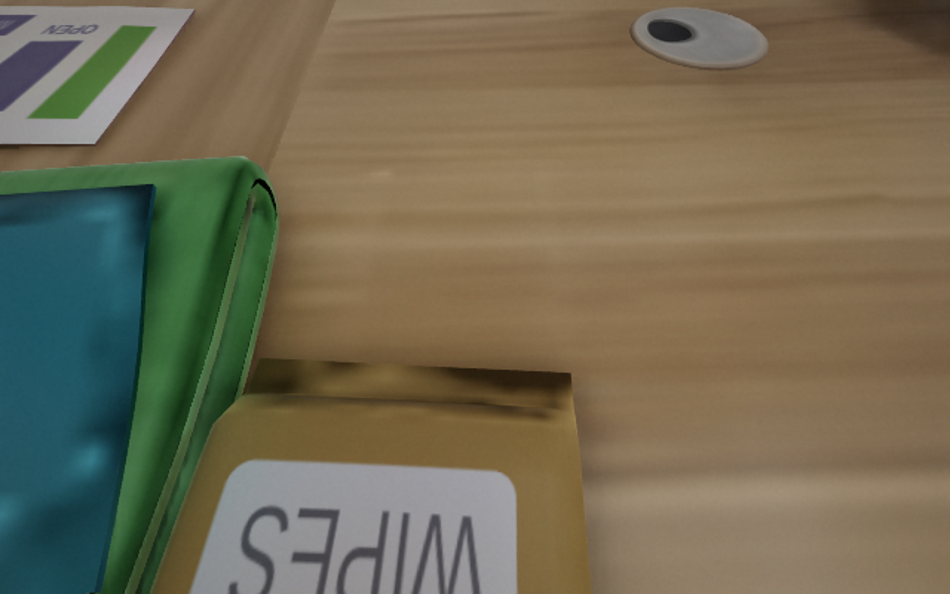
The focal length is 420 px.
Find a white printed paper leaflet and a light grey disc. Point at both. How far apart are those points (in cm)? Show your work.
White printed paper leaflet: pixel (91, 48), depth ≈ 22.4 cm
Light grey disc: pixel (676, 42), depth ≈ 22.9 cm
Gap across the image ≈ 31.4 cm
Depth gap = 22.9 − 22.4 = 0.5 cm
Distance = √(gap across the image² + depth gap²) = √(31.4² + 0.5²) = 31.4 cm
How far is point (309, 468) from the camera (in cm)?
7.4
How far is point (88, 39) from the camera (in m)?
0.229
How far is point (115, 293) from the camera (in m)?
0.095
